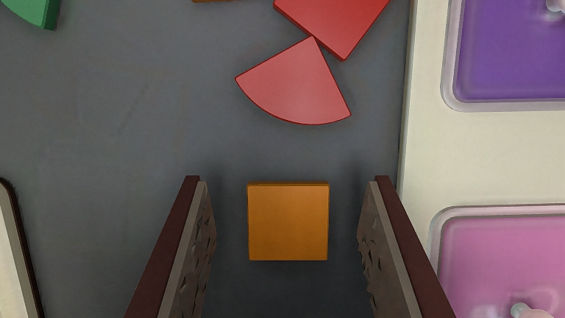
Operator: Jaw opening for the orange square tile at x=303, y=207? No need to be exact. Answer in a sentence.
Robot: It's about 3 cm across.
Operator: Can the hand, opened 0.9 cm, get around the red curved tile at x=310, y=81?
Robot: no
